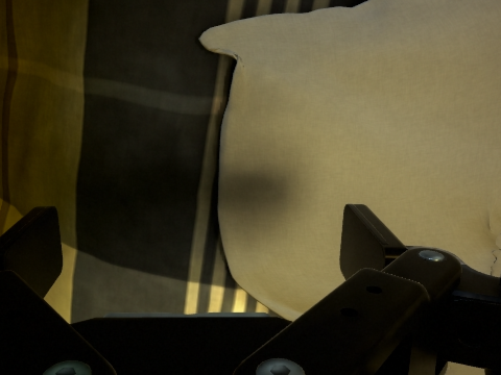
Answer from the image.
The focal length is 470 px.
pointing line of jaws within 2 inches of the spot at pixel x=53, y=5
Return a boolean.
Answer:
false
How far would my fingertips travel in a straight line to get to the spot at pixel x=495, y=242? [inches]
Answer:
5.2
what correction lines the end effector up with the spot at pixel x=68, y=19? horizontal and vertical
[inches]
Answer:
left 2.3, up 2.6
how far ahead of the gripper tips is the spot at pixel x=53, y=5 along its axis
[inches]
Answer:
3.0
how far in front of the tool tip is the spot at pixel x=68, y=19, along the approach
[inches]
Answer:
2.6
